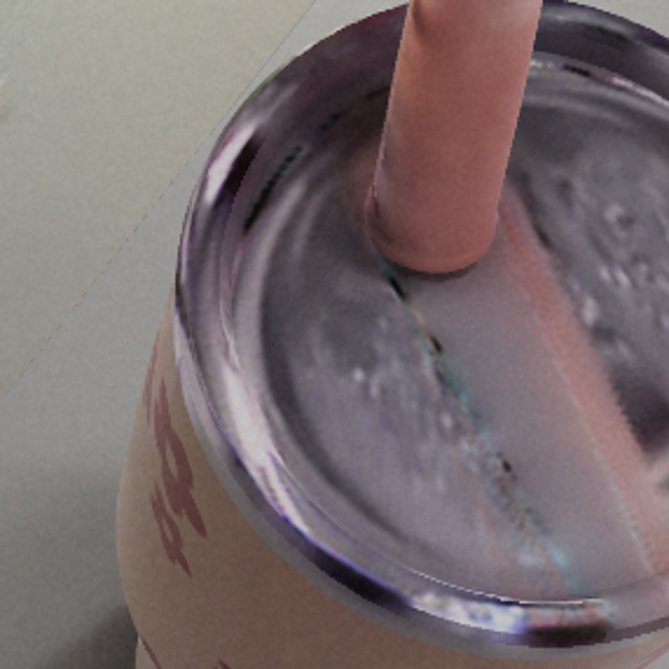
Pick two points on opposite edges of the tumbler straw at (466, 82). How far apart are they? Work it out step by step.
True size ≈ 1.6 cm
Edges: (395, 68), (523, 94)
Apparent size = √((523 − 395)² + (94 − 68)²) = 131 px
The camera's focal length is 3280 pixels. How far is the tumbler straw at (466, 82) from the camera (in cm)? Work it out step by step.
Distance = focal length × true size / apparent size = 3280 × 1.6 / 131 = 40.1 cm
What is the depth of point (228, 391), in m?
0.422
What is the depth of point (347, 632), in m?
0.435
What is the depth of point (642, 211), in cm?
45.3
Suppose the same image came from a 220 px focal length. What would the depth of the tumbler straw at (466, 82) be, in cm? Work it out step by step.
Distance = focal length × true size / apparent size = 220 × 1.6 / 131 = 2.7 cm
